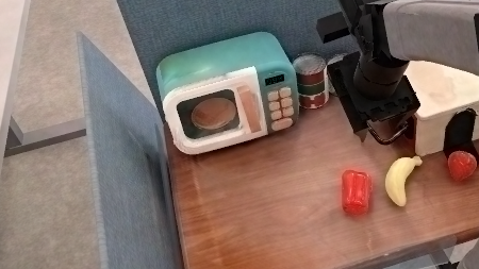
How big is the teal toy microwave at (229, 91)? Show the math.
Real size ≈ 21.7 cm
Edge pixels: (164, 110), (295, 74)
Apparent size = sqrt((295 - 164)^2 + (110 - 74)^2) = 136 px
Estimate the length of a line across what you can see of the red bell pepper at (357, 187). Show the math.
Real size ≈ 6.5 cm
Edge pixels: (357, 171), (357, 215)
Apparent size = 215 - 171 = 44 px
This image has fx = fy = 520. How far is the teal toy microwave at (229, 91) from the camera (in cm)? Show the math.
Depth = focal length * real size / apparent size = 520 * 21.7 / 136 = 83.0 cm
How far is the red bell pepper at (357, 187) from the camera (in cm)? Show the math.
Depth = focal length * real size / apparent size = 520 * 6.5 / 44 = 76.8 cm
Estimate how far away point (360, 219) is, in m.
0.764
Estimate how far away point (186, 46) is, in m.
0.891
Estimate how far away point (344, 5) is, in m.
0.628
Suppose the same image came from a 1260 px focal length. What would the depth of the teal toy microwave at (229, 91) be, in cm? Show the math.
Depth = focal length * real size / apparent size = 1260 * 21.7 / 136 = 201.0 cm
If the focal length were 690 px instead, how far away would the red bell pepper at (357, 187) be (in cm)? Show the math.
Depth = focal length * real size / apparent size = 690 * 6.5 / 44 = 101.9 cm
